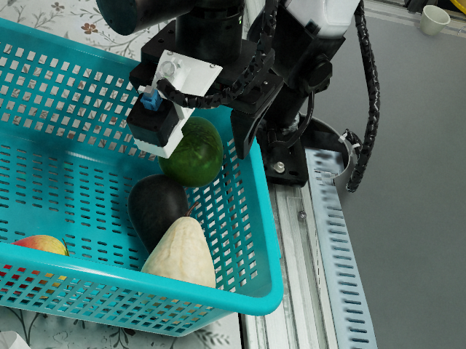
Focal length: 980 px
What's the camera depth reading for the small white cup? Measure in cm.
Answer: 133 cm
For a two-finger grasp, how wide is the small white cup? Measure in cm.
Answer: 4 cm
Find the real distance, not the image one, between the turquoise plastic basket at (263,300) and the small white cup at (429,25). Measure in cm.
Answer: 65 cm
Find the distance between the turquoise plastic basket and the camera. Measure in cm.
Answer: 79 cm
